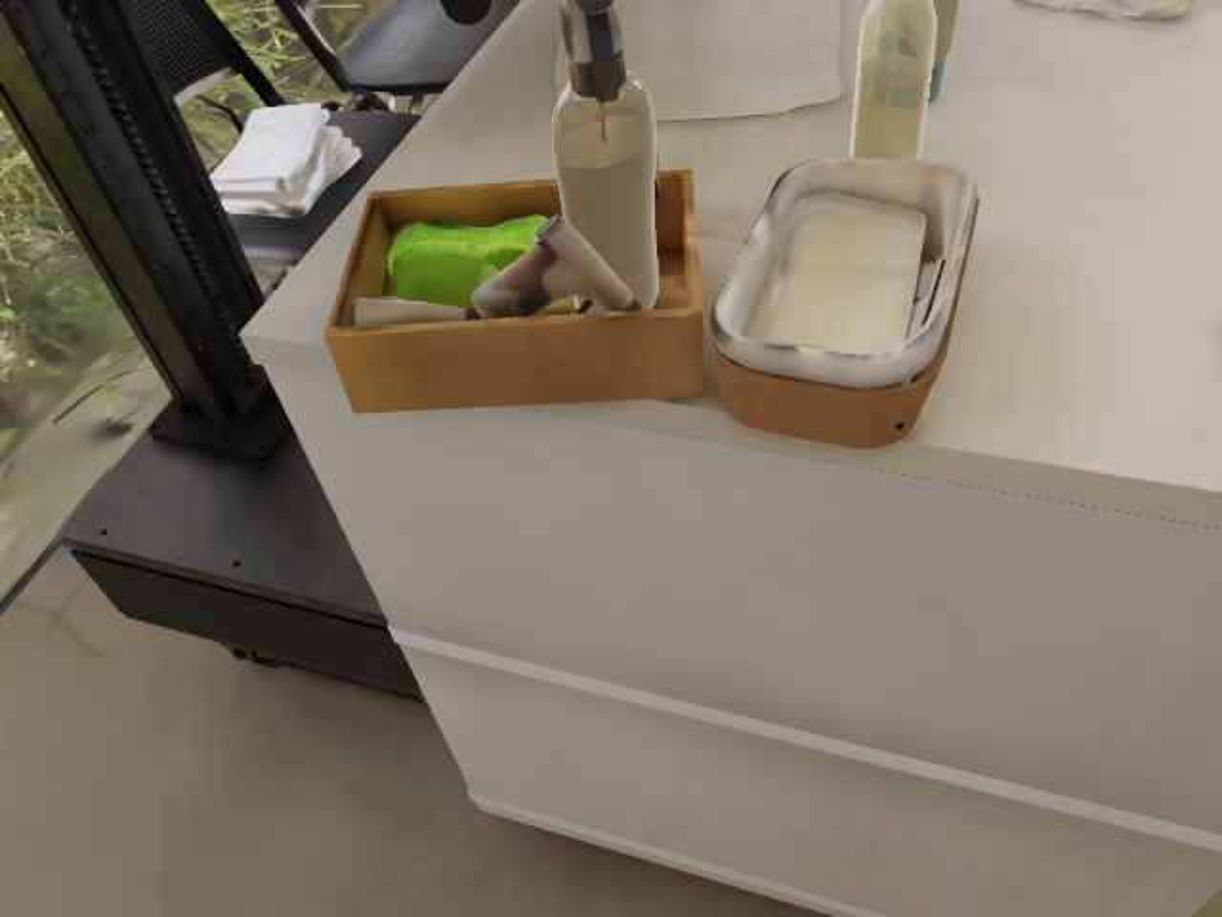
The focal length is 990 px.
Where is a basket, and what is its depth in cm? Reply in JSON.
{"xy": [827, 377], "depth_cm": 53.6}
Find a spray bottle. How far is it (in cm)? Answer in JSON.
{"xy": [619, 203], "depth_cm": 59.3}
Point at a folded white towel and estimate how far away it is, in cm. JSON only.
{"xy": [304, 151], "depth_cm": 161.6}
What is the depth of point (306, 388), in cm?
73.9
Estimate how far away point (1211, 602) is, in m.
0.599
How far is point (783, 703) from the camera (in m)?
0.859
